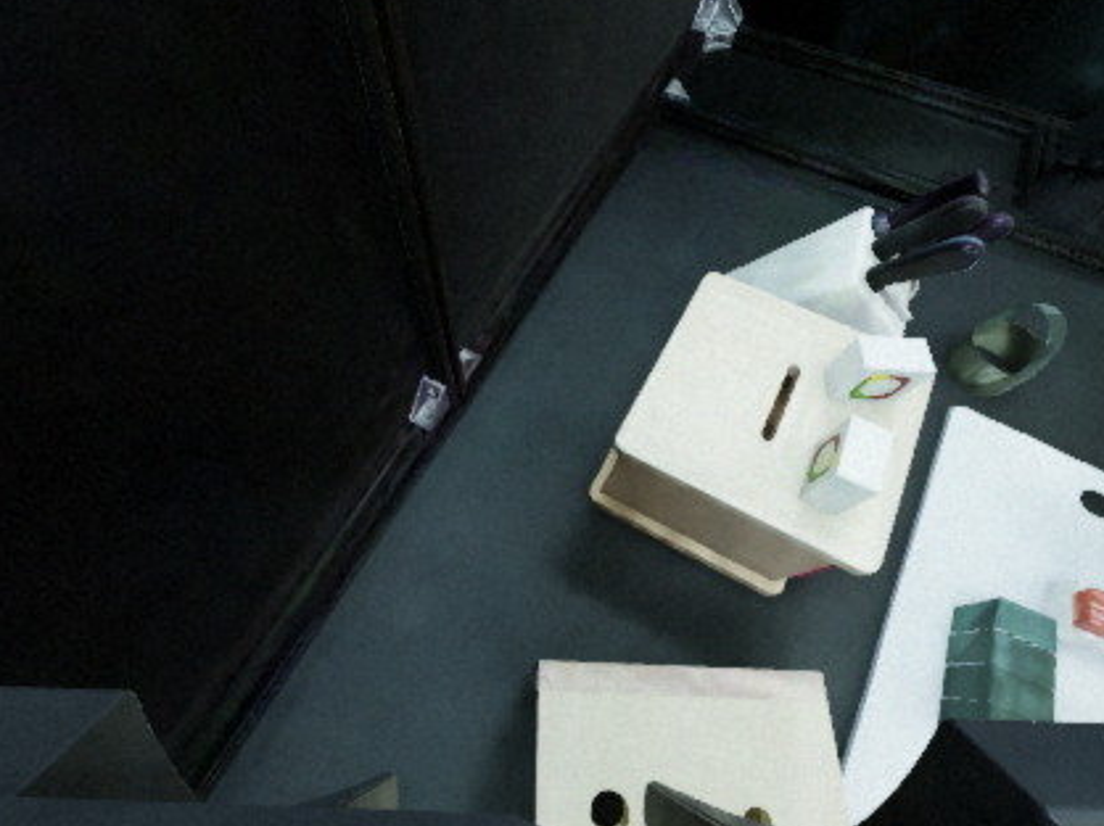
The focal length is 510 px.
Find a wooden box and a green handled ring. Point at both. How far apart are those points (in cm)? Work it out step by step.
Wooden box: at (738, 402), depth ≈ 30.1 cm
Green handled ring: at (960, 354), depth ≈ 42.9 cm
Offset in the image plane ≈ 24.5 cm
Depth offset = 42.9 - 30.1 = 12.8 cm
Total distance = √(offset in the image plane² + depth offset²) = √(24.5² + 12.8²) = 27.6 cm
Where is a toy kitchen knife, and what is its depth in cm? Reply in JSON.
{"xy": [954, 222], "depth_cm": 29.4}
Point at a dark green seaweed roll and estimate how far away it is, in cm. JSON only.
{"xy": [991, 613], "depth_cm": 32.1}
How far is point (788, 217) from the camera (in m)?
0.518
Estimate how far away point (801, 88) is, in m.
0.607
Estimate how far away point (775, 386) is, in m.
0.306
